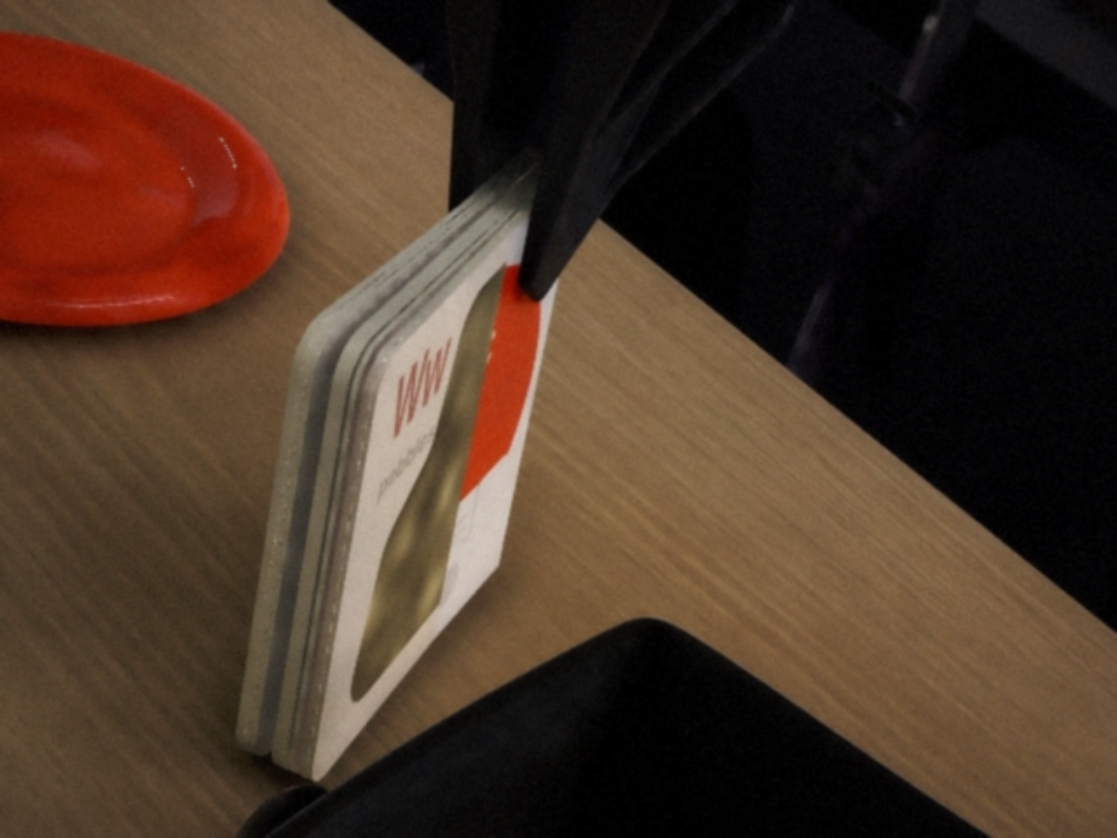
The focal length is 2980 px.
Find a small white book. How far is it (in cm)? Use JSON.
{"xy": [349, 533], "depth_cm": 53.6}
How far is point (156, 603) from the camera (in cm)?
61.0
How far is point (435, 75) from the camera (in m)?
2.45
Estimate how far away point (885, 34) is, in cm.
94.3
